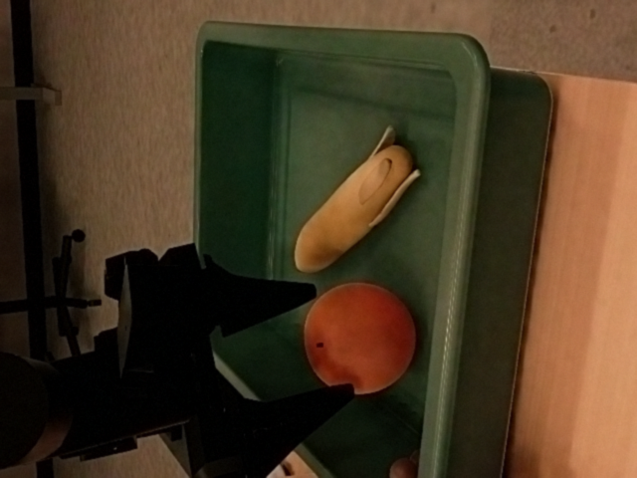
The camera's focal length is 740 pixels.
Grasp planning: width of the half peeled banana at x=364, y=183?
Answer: 1.4 inches
